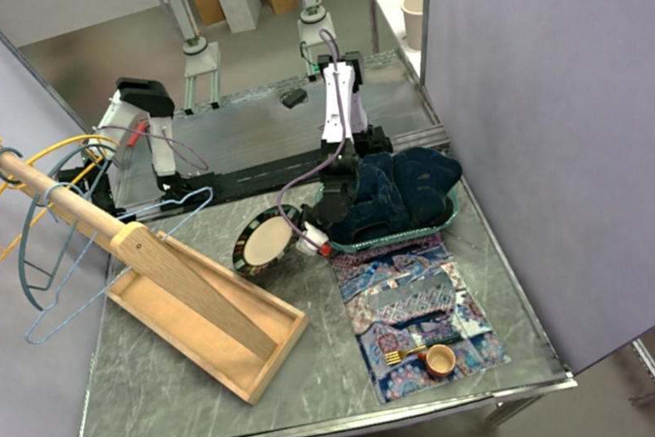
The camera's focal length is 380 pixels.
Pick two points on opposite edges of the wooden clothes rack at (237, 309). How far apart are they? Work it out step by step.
True size ~ 23.9 cm
Edge pixels: (138, 319), (186, 246)
Size in the image = sqrt((186 - 138)**2 + (319 - 246)**2) = 87 px
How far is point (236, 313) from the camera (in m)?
0.703
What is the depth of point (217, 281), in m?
1.088
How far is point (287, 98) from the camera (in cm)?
145.5
